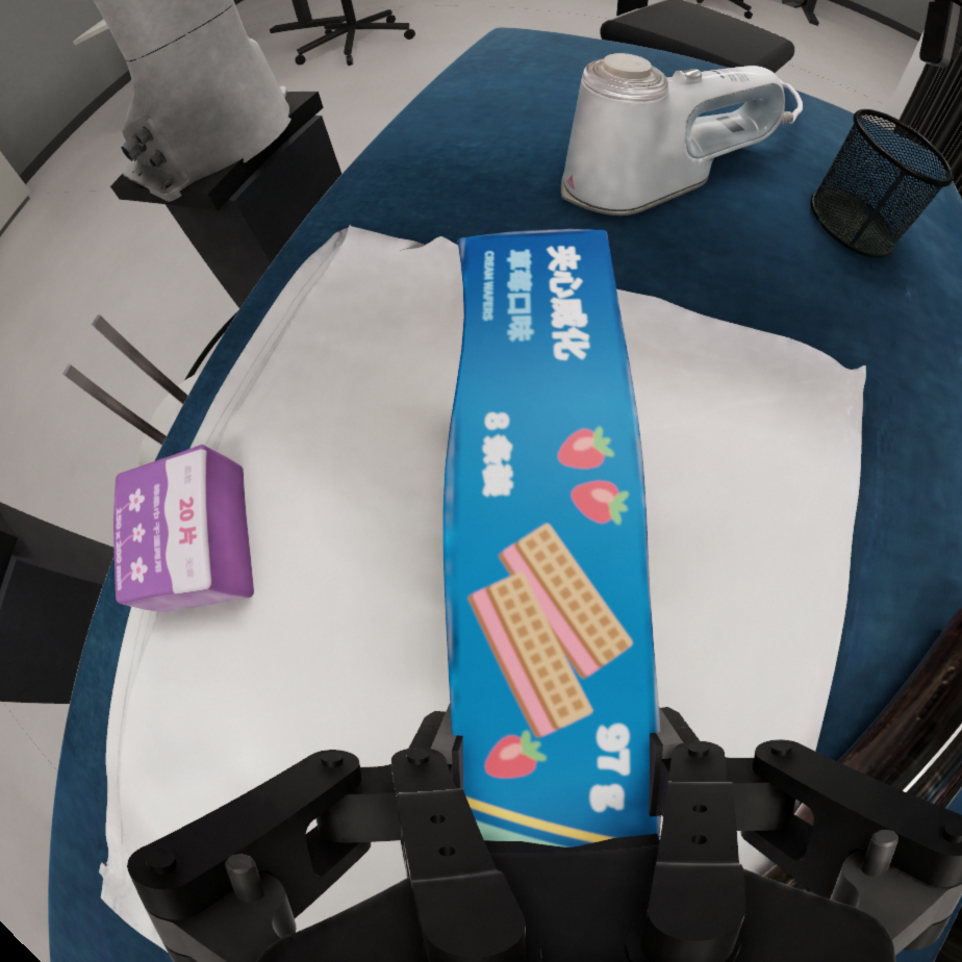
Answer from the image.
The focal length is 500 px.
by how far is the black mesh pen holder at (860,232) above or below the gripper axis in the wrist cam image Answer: 0.263 metres up
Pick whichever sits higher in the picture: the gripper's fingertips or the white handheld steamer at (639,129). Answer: the white handheld steamer at (639,129)
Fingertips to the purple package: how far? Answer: 0.178 metres
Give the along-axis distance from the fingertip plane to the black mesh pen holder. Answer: 0.144 metres
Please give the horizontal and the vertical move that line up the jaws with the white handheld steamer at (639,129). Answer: 0.063 metres right / 0.295 metres up
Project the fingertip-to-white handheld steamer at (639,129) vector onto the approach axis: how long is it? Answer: 0.104 metres
